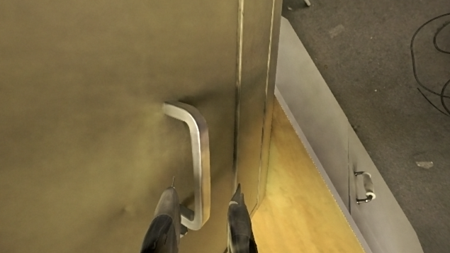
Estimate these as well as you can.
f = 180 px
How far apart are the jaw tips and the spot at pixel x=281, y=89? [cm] 35.1 cm
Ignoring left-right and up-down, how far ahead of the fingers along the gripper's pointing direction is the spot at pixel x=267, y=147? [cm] 19.9 cm
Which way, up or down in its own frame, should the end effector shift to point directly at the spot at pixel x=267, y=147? down
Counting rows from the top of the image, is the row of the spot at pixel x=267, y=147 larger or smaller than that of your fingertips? smaller
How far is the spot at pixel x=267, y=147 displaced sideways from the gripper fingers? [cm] right 9.5 cm
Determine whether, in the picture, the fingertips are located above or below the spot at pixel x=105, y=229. above
